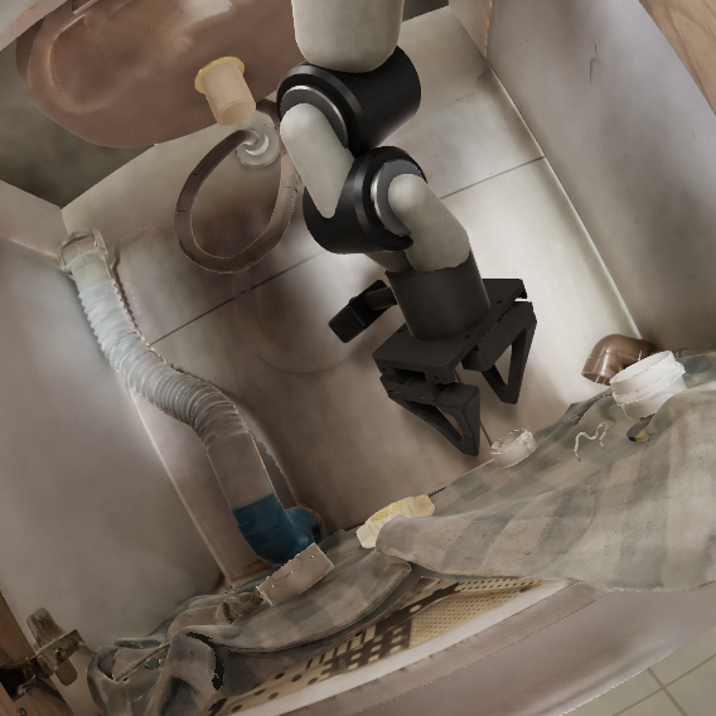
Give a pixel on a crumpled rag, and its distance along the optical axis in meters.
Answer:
(246, 606), 0.344 meters

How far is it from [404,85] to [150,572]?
40.1cm

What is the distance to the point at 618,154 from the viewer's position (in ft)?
1.188

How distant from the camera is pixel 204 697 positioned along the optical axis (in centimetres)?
23.6

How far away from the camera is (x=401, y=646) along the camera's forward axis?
224mm

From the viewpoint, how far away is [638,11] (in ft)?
0.816

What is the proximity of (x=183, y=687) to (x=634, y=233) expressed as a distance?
17.56 inches

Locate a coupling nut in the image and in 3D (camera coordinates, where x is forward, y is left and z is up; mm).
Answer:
(286, 584), at (303, 45, -132)

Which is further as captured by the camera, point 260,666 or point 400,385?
point 400,385

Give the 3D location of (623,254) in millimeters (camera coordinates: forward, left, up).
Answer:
(435, -230, 94)

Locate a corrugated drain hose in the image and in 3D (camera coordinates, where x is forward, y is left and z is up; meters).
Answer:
(246,489), at (0.431, 0.092, -0.105)

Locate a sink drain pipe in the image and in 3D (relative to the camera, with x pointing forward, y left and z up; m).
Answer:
[227,88], at (0.336, 0.094, 0.180)

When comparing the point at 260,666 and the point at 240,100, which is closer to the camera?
the point at 260,666

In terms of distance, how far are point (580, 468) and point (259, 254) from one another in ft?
0.853

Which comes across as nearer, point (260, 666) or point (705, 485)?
point (705, 485)

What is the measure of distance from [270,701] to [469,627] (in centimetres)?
10.6

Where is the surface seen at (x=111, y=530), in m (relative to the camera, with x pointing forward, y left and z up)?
(0.396, 0.201, -0.133)

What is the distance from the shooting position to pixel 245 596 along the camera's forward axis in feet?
1.203

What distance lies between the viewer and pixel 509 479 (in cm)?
35.6

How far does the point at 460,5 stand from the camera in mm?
487

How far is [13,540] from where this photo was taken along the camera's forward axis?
0.967 feet
